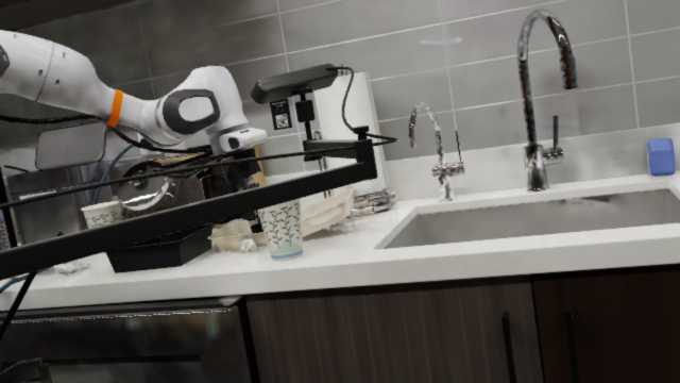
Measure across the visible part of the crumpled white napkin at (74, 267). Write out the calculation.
Physical size: about 7.0 cm
Endpoints: (55, 270), (89, 265)
Size in pixels = sqrt((89 - 55)^2 + (270 - 265)^2) = 34 px
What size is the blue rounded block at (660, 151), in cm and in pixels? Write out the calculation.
Physical size: about 8.0 cm
Endpoints: (659, 138), (662, 175)
Size in pixels = sqrt((662 - 659)^2 + (175 - 138)^2) = 37 px
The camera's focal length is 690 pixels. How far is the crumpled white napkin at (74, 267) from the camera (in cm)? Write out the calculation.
Depth = focal length * physical size / size in pixels = 690 * 7.0 / 34 = 142.1 cm
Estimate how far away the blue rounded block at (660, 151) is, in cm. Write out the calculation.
Depth = focal length * physical size / size in pixels = 690 * 8.0 / 37 = 149.2 cm
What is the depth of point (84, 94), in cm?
124.1
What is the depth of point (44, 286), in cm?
137.1
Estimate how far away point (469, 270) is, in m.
1.092
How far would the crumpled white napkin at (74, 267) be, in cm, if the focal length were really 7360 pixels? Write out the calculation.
Depth = focal length * physical size / size in pixels = 7360 * 7.0 / 34 = 1515.3 cm
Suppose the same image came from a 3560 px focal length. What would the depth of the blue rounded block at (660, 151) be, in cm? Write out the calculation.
Depth = focal length * physical size / size in pixels = 3560 * 8.0 / 37 = 769.7 cm
